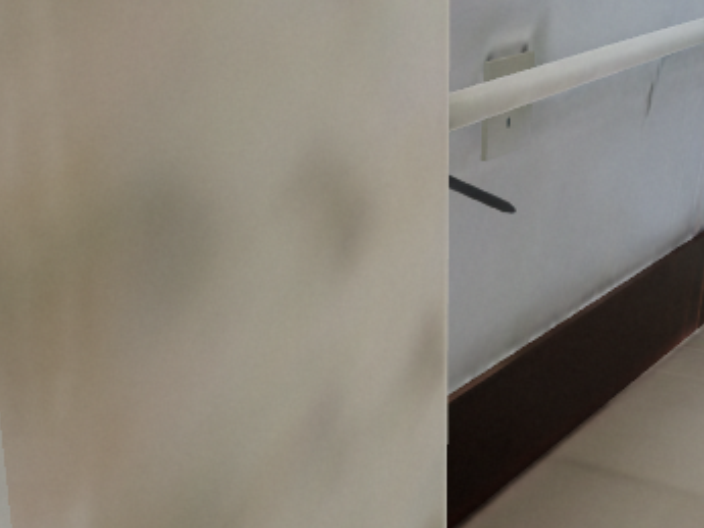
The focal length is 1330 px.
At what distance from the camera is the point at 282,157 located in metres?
0.420

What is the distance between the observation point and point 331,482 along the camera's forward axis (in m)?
0.478

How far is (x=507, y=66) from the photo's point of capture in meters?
1.084

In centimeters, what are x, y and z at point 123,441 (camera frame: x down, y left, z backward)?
(4.8, 6.1, -36.6)

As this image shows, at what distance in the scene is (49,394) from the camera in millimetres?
343

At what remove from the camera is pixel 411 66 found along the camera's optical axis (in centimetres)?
49.2

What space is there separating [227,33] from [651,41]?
899 mm

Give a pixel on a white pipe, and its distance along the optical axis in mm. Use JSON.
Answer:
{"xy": [492, 96], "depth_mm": 948}

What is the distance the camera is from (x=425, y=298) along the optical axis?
53.0cm

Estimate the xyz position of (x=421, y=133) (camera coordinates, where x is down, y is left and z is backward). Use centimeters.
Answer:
(-5.0, -2.7, -50.7)

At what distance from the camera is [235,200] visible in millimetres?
399

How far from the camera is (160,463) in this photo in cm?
38.2

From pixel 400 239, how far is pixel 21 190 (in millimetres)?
201
